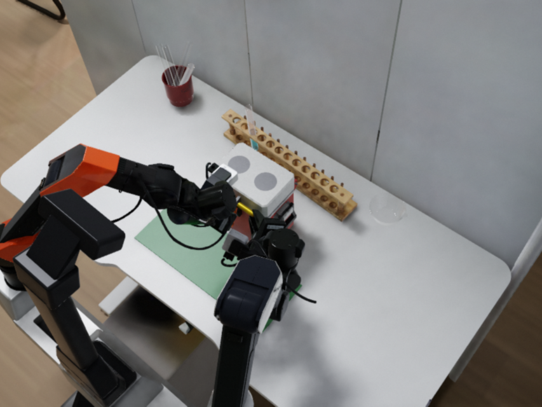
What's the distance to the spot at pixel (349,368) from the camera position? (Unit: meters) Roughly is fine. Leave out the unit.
1.4
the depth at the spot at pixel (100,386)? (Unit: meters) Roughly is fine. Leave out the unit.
1.3
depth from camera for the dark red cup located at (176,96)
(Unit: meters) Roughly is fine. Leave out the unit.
1.8
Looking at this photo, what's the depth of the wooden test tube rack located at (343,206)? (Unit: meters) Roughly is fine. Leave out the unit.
1.6
